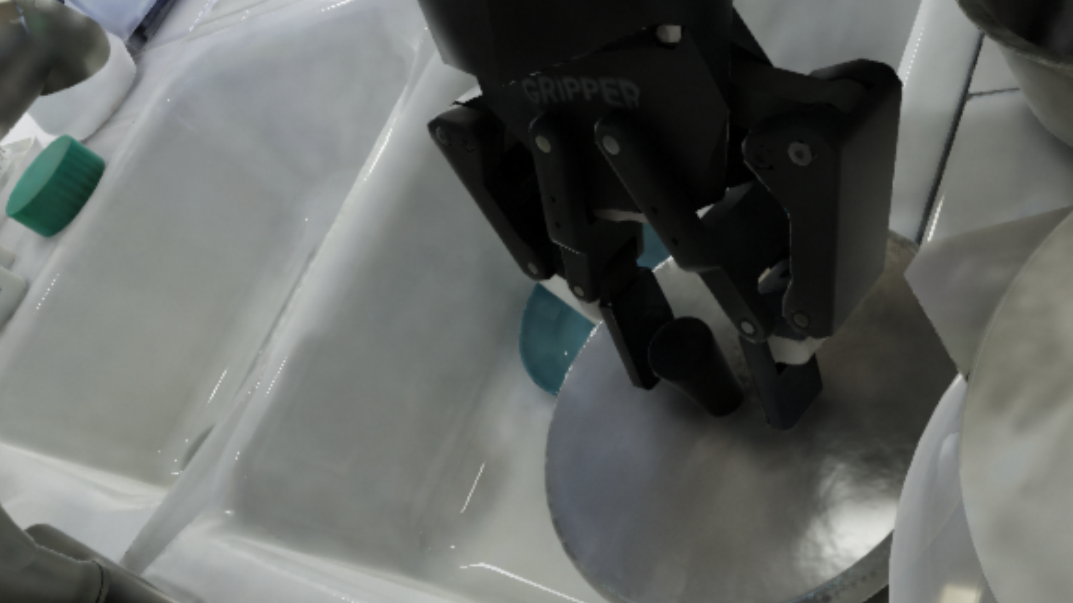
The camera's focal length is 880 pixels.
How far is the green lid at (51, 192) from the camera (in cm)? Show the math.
True size ≈ 9.7 cm
Edge pixels: (28, 227), (83, 145)
Apparent size = sqrt((83 - 28)^2 + (227 - 145)^2) = 99 px
Distance = focal length * true size / apparent size = 880 * 9.7 / 99 = 86.2 cm
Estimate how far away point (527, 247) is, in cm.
27.3
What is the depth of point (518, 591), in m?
0.57
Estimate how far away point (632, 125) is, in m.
0.20
